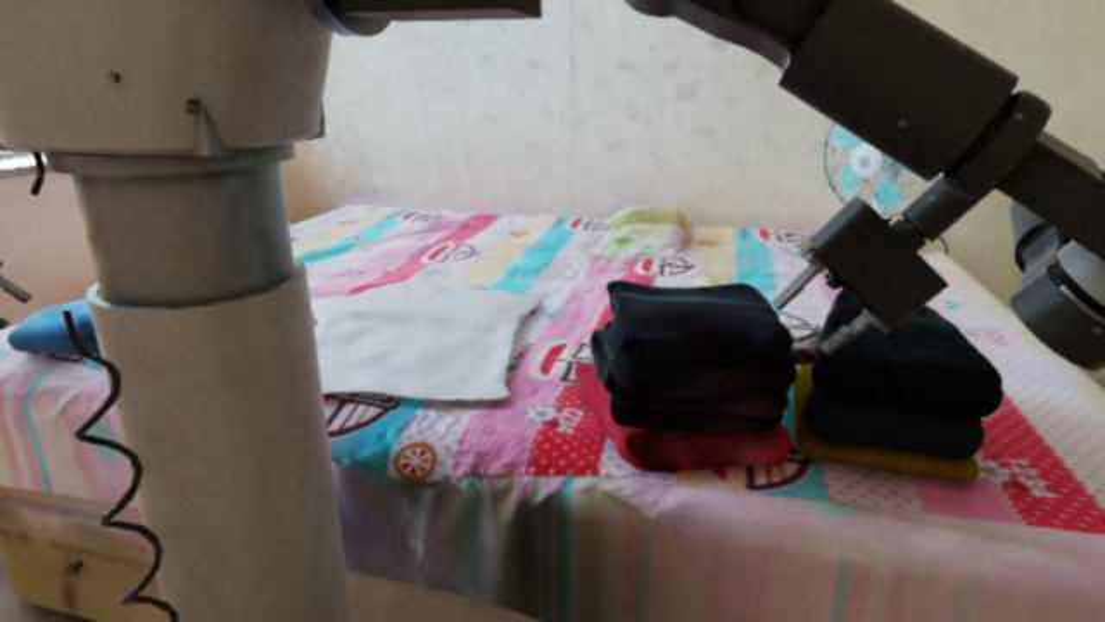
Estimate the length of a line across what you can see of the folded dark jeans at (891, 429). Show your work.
Physical size ≈ 5.6 cm
Endpoints: (888, 449), (896, 406)
Size in the image = √((896 - 888)² + (449 - 406)²) = 44 px
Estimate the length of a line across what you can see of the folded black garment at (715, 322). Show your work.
Physical size ≈ 21.2 cm
Endpoints: (613, 320), (783, 324)
Size in the image = √((783 - 613)² + (324 - 320)²) = 170 px
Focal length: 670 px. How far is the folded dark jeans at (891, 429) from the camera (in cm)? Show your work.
Distance = focal length · physical size / size in the image = 670 · 5.6 / 44 = 85.3 cm
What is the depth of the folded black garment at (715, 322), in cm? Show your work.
Distance = focal length · physical size / size in the image = 670 · 21.2 / 170 = 83.6 cm
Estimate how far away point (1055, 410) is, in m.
1.003
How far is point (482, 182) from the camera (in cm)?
241.4
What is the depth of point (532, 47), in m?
2.211
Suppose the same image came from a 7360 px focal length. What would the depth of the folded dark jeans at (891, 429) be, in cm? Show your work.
Distance = focal length · physical size / size in the image = 7360 · 5.6 / 44 = 936.7 cm
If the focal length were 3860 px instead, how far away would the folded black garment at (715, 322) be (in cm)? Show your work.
Distance = focal length · physical size / size in the image = 3860 · 21.2 / 170 = 481.4 cm
